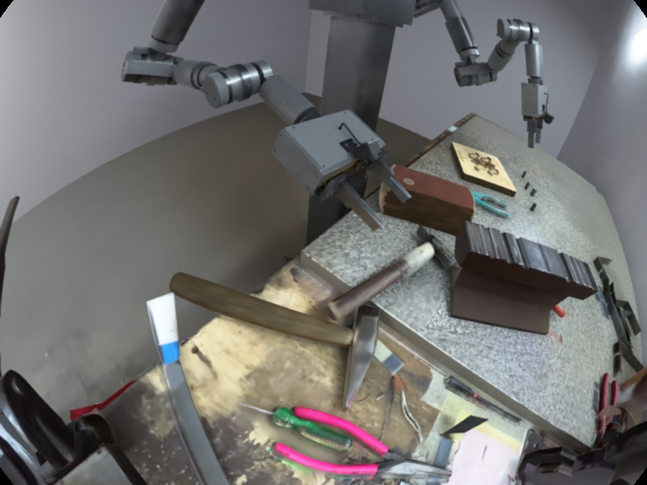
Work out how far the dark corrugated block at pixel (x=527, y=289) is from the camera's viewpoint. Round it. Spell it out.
thirty-two centimetres
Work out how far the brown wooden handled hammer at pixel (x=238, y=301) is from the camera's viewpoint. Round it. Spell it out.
thirty-three centimetres
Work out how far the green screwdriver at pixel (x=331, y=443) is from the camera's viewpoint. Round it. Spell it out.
twenty-three centimetres
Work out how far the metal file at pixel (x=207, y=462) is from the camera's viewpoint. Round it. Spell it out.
twenty centimetres
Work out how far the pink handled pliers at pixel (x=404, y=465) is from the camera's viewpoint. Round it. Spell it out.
twenty-two centimetres
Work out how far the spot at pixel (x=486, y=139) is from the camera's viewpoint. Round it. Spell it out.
eighty-nine centimetres
